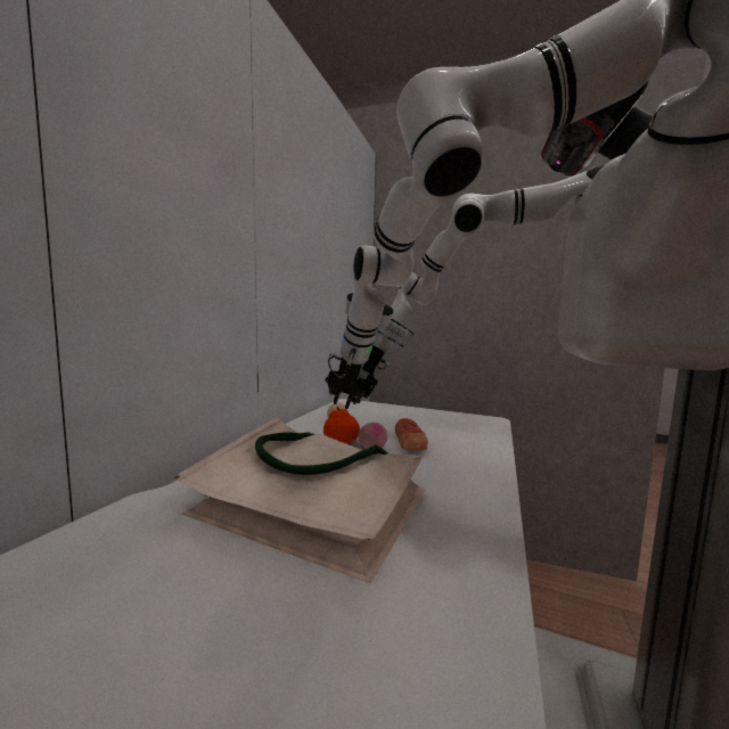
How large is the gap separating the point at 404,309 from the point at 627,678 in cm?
88.0

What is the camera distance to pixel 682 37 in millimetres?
303

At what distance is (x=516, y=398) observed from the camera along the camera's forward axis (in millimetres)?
1452

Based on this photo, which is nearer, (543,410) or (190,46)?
(190,46)

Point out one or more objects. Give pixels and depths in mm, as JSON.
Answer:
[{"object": "beige handbag", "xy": [359, 494], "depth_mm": 482}, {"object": "pink round toy", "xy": [374, 435], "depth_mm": 758}, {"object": "orange striped bread", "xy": [408, 431], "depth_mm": 801}]

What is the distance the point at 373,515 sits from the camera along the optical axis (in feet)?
1.41

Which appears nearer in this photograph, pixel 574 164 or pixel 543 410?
pixel 574 164

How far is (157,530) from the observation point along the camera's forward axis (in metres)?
0.47

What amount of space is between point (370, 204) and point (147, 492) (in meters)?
1.34

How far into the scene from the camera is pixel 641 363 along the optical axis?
0.44 metres

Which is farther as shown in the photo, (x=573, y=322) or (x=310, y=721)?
(x=573, y=322)

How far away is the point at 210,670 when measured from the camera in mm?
285

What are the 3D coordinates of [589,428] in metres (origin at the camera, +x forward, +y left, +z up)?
(1.390, -0.917, -0.262)

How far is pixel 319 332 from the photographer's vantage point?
111.6 cm

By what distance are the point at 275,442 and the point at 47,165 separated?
0.51 meters

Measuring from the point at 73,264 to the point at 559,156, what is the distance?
2.346ft

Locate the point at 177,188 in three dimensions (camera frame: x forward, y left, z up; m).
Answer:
(0.609, 0.335, 0.314)

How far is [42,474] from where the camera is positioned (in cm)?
45.5
